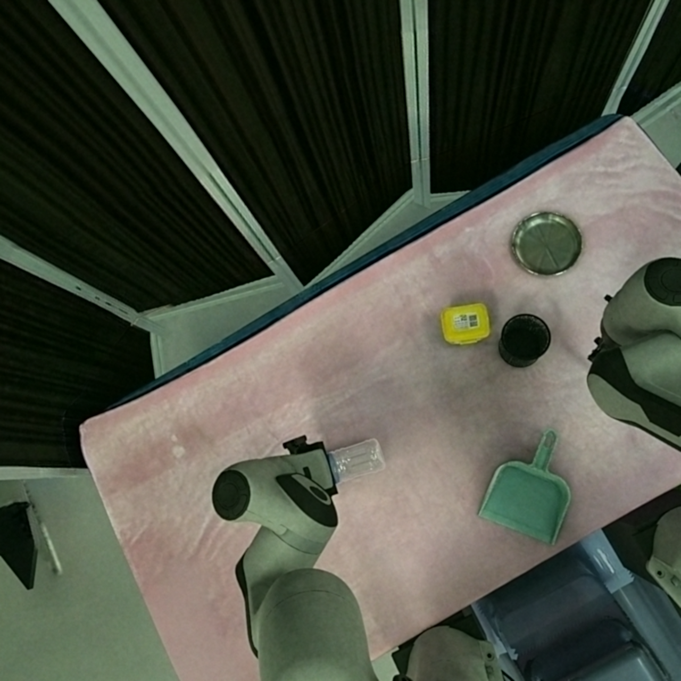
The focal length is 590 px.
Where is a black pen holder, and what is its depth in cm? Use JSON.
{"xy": [524, 350], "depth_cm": 118.1}
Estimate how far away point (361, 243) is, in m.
2.010
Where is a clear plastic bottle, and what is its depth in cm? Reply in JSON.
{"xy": [343, 461], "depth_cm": 113.9}
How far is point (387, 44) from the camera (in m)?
1.256
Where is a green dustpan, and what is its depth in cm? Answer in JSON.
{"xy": [538, 498], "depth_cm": 112.4}
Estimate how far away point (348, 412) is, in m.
1.220
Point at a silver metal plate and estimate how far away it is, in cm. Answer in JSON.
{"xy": [545, 244], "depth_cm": 122.0}
